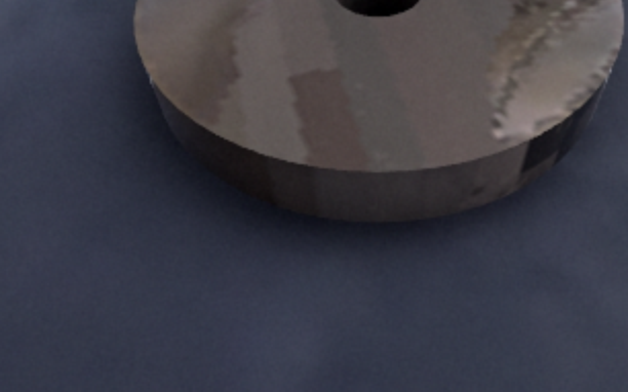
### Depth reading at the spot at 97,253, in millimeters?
Its depth is about 71 mm.

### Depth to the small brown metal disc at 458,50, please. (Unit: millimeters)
Roughly 74 mm.

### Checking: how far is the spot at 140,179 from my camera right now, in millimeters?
Approximately 78 mm.

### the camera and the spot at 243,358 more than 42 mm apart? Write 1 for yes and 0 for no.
1

